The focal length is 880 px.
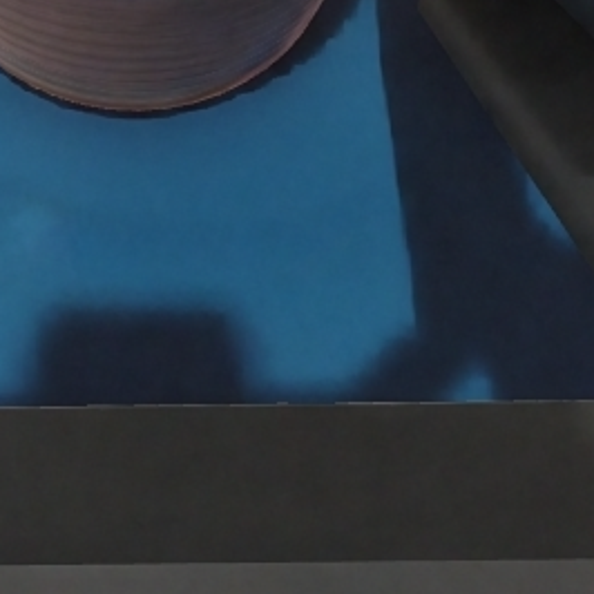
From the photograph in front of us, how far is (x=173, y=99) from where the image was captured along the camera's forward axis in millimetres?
111

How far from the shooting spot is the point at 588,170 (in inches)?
2.83

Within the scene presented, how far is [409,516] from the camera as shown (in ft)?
0.079

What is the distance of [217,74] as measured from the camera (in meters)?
0.107

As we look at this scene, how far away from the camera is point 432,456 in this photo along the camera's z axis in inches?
1.01

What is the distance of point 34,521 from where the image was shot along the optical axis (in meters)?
0.022

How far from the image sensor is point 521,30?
3.36 inches

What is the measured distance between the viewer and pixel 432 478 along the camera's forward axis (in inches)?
0.99

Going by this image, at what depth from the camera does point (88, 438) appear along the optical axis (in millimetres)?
25
